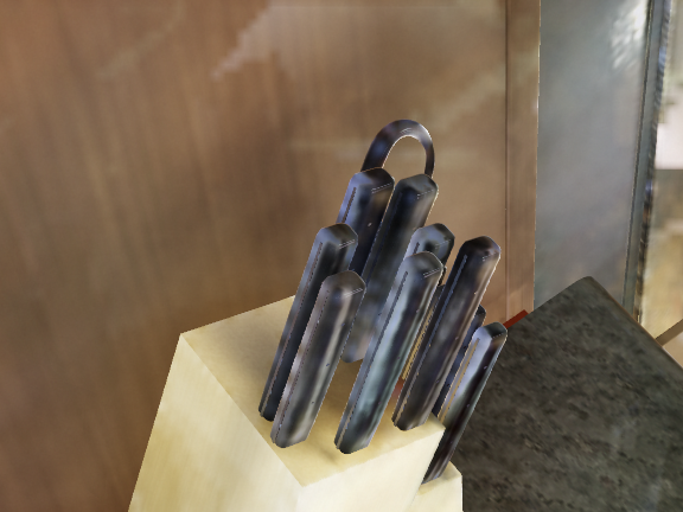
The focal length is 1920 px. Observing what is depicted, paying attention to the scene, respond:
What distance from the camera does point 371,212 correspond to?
2.937 ft

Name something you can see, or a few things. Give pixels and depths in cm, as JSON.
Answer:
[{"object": "knife block scissors", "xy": [396, 127], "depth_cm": 92.5}]

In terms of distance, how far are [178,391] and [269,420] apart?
0.217 ft

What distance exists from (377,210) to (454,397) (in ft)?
0.393

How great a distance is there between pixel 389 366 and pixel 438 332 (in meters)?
0.032

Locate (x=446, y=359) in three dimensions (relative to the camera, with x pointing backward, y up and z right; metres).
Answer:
(-0.914, -0.049, 0.050)

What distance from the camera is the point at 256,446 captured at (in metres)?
0.924

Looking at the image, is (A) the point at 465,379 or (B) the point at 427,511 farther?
(B) the point at 427,511

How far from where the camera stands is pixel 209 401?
0.948 metres

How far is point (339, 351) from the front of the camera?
0.880m

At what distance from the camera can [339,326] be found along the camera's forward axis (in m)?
0.864

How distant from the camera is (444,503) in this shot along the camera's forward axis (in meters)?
1.026

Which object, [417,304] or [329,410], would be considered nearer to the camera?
[417,304]

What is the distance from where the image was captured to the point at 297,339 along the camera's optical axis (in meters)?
0.888

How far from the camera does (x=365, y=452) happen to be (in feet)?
3.043

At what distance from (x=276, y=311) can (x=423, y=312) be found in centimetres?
13.6

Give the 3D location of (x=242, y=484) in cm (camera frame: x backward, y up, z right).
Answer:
(-94.3, -11.2, -4.9)

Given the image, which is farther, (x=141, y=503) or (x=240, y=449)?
(x=141, y=503)
